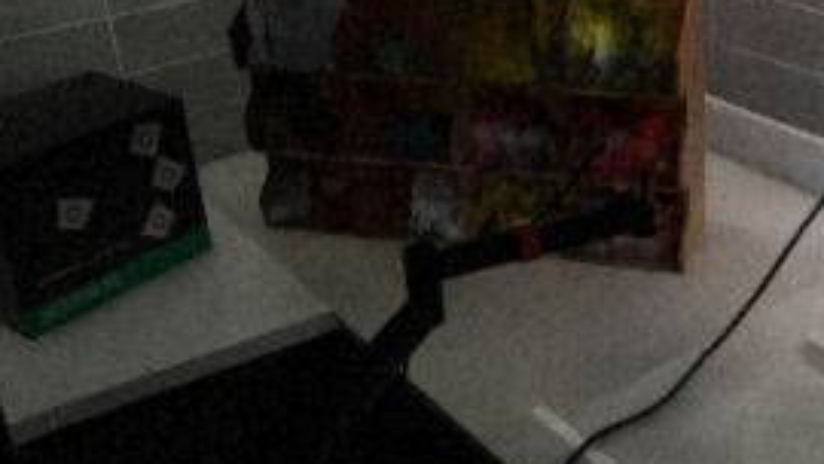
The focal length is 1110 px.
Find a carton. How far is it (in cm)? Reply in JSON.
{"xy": [77, 212], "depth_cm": 151.8}
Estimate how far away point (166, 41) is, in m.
1.89
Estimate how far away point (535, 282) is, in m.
1.59
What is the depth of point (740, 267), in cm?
160.3
